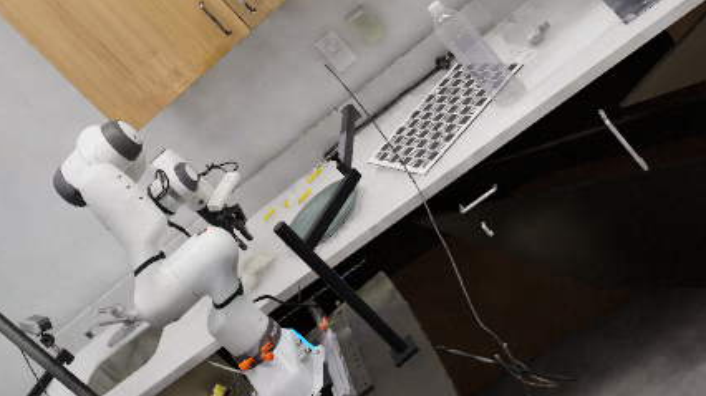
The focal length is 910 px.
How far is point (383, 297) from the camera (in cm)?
205.2
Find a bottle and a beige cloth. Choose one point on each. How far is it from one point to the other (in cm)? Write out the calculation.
Bottle: at (478, 62), depth ≈ 205.5 cm
Beige cloth: at (261, 260), depth ≈ 250.3 cm
Gap across the image ≈ 68.4 cm
Depth gap = 250.3 - 205.5 = 44.8 cm
Distance = √(gap across the image² + depth gap²) = √(68.4² + 44.8²) = 81.8 cm
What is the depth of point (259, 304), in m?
2.33
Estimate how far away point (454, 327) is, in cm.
280.3
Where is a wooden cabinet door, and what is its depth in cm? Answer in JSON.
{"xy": [156, 43], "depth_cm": 231.7}
